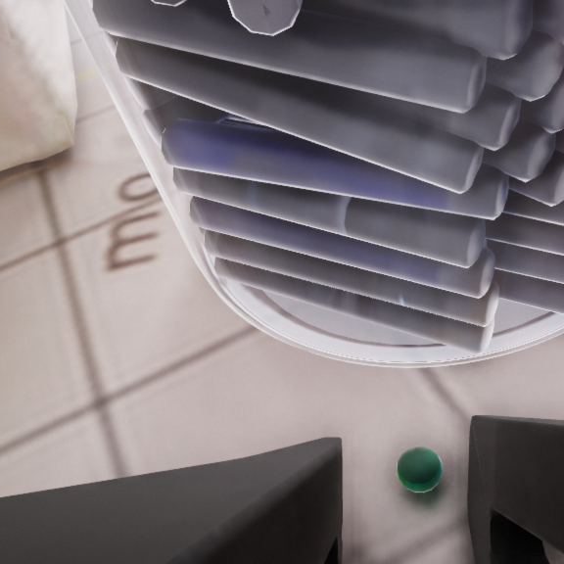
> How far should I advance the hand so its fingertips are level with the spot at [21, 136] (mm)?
80 millimetres
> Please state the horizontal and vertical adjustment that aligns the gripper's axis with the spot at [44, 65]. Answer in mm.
left by 83 millimetres, up by 63 millimetres
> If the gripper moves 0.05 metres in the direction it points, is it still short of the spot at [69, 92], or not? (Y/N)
Y
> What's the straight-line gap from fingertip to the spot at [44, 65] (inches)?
5.3 inches
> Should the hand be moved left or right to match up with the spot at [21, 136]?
left
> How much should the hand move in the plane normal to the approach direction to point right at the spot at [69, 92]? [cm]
left by 8.2 centimetres, up by 5.7 centimetres
